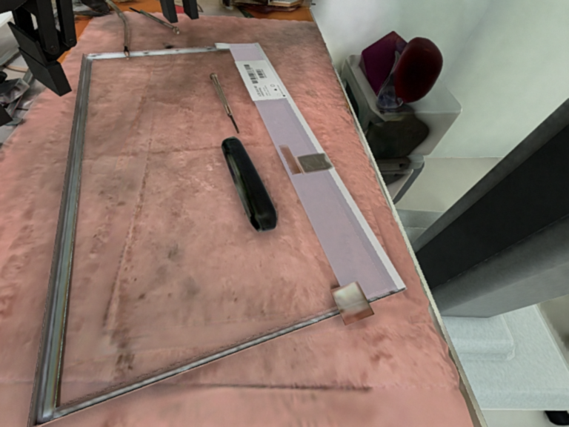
distance from camera to the spot at pixel <127, 180>:
0.189 m
depth order the spot at pixel <326, 270> vs the spot at pixel <235, 96> - farther:
the spot at pixel <235, 96>
estimated depth of the spot at pixel <141, 121>:
0.226 m
